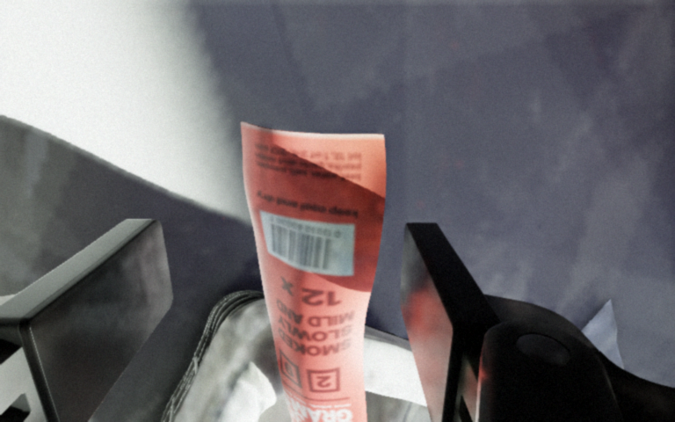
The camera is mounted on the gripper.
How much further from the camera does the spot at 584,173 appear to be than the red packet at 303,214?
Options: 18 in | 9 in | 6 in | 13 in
9 in
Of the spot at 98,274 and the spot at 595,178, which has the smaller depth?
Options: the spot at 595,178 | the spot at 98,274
the spot at 98,274
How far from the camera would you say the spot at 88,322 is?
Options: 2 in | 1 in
2 in
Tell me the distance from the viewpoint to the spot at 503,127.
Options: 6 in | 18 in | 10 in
10 in
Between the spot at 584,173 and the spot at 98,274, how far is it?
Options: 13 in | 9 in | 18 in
13 in
